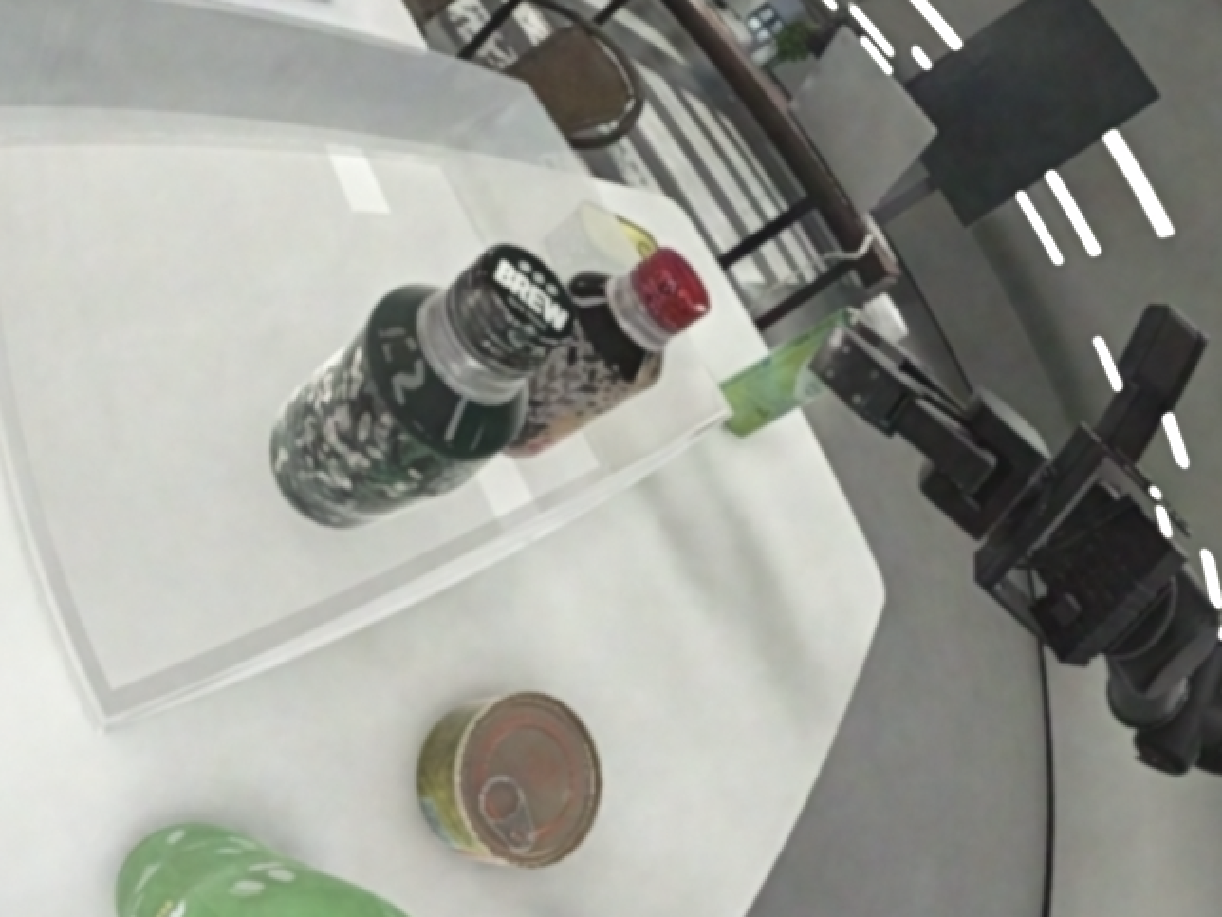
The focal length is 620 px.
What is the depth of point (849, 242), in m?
1.074
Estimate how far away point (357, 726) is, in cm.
21.0
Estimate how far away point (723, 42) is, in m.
1.143
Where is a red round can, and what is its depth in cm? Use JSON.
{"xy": [486, 796], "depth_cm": 20.0}
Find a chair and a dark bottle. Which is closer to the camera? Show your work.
Chair: at (594, 92), depth ≈ 127.6 cm
Dark bottle: at (340, 441), depth ≈ 19.3 cm
Comparison: 19.3 < 127.6
Closer: dark bottle
